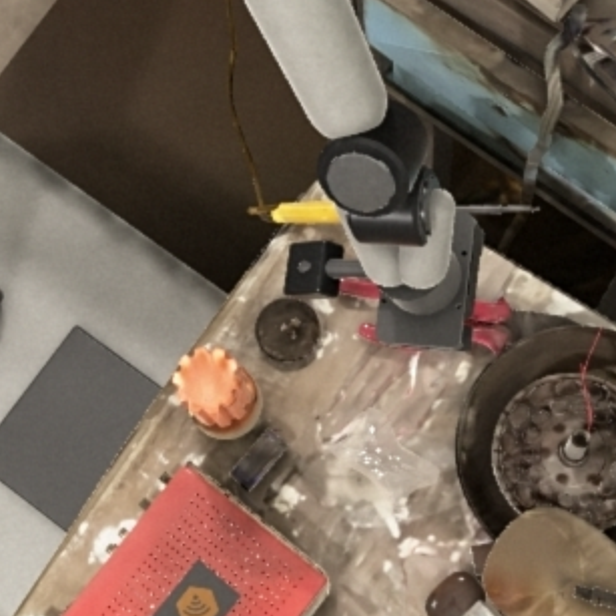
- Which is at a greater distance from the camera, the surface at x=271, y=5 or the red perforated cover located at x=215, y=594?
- The red perforated cover located at x=215, y=594 is more distant.
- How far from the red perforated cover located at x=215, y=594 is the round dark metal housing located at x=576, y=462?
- About 0.30 m apart.
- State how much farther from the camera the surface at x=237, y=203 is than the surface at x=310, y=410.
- It's 0.86 m farther away.
